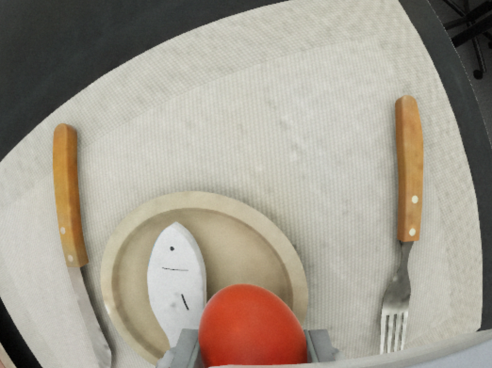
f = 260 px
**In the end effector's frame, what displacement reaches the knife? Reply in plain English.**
Estimate: 121 mm left, 55 mm up and 23 mm forward.

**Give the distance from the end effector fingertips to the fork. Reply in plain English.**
Roughly 142 mm.

